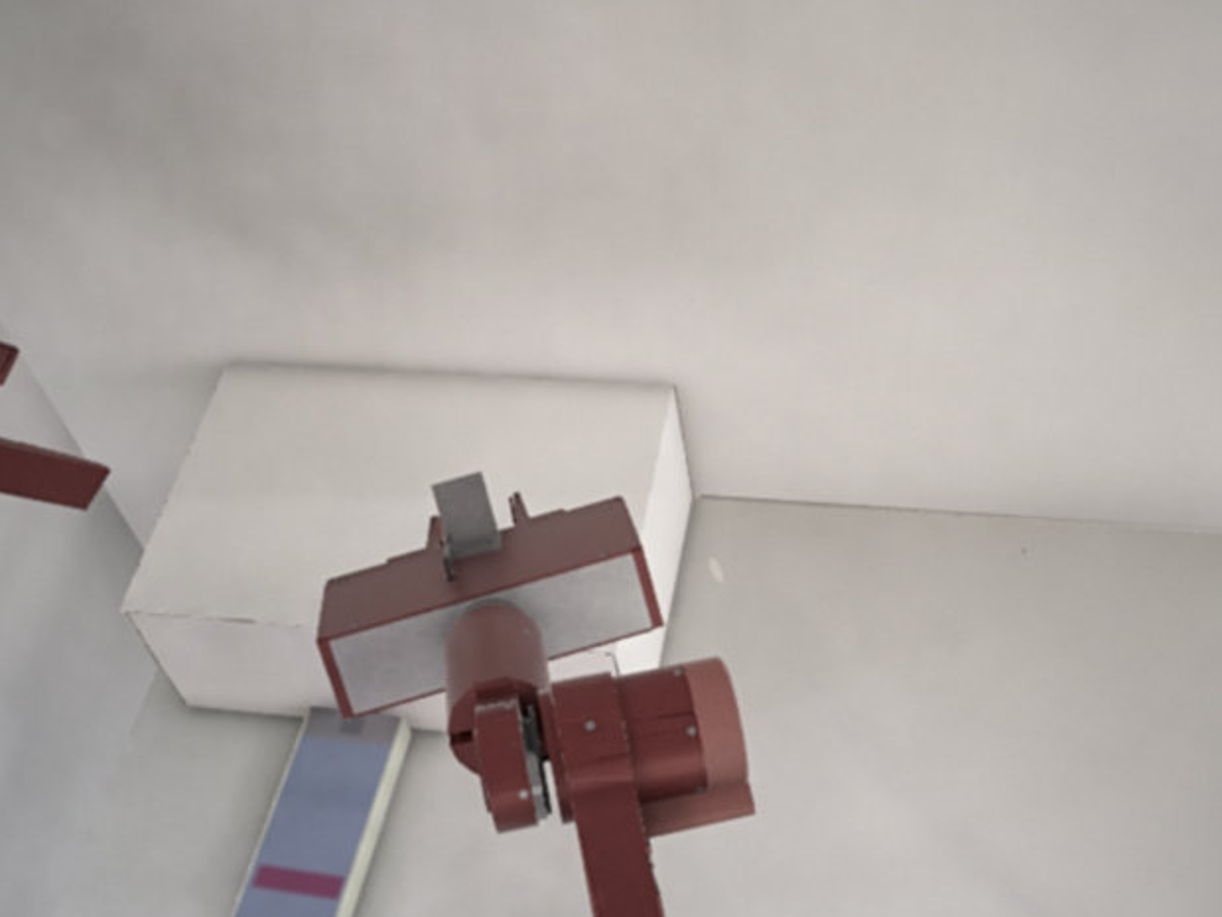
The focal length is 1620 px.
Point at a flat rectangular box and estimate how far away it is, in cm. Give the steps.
Position in the image: (310, 904)
Endpoints: (270, 810), (374, 844)
Size in pixels = sqrt((374 - 270)**2 + (844 - 810)**2) = 109 px
Real size ~ 7.3 cm
Distance from the camera = focal length * real size / size in pixels = 1620 * 7.3 / 109 = 108.5 cm
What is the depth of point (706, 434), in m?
1.134
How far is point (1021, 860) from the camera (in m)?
0.989
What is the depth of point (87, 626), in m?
1.316
